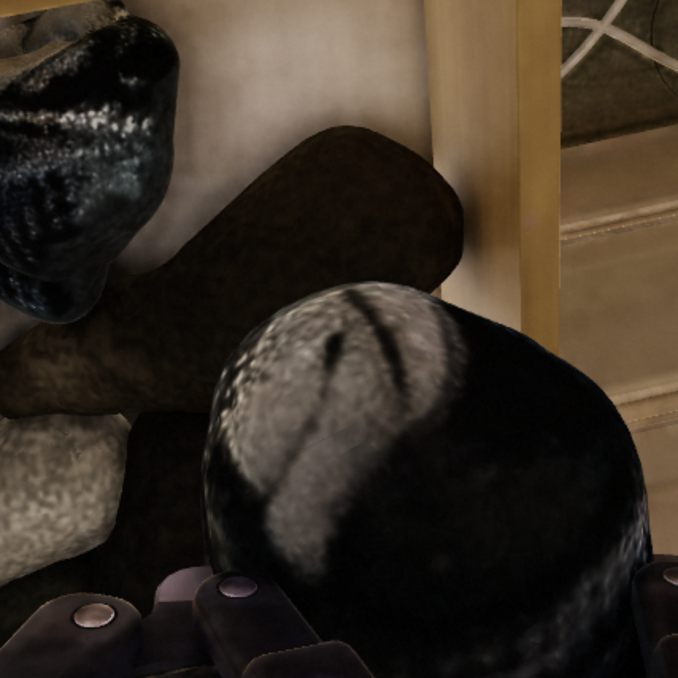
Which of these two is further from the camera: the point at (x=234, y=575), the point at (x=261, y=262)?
The point at (x=261, y=262).
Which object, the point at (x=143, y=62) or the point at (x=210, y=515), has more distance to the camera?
The point at (x=143, y=62).
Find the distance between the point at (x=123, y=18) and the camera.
0.282 m.
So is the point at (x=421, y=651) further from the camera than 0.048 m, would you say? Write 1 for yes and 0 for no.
1
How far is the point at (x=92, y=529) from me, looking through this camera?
0.348 m.
